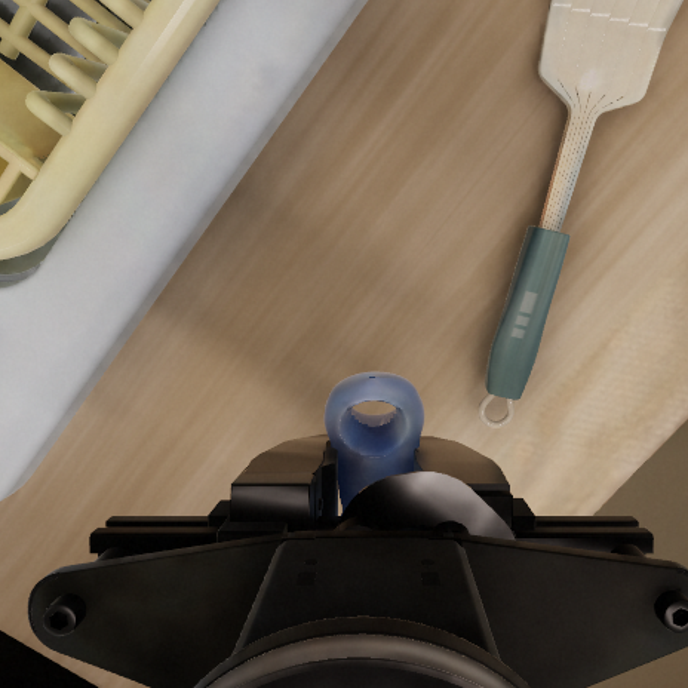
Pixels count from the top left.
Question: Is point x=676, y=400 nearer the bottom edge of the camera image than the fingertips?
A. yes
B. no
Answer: B

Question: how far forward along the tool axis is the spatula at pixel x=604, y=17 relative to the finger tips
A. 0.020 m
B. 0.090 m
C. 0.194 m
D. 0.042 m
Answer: D

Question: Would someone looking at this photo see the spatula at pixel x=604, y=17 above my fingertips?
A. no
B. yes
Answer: B

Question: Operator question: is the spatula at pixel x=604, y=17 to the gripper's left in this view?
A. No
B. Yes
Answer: A

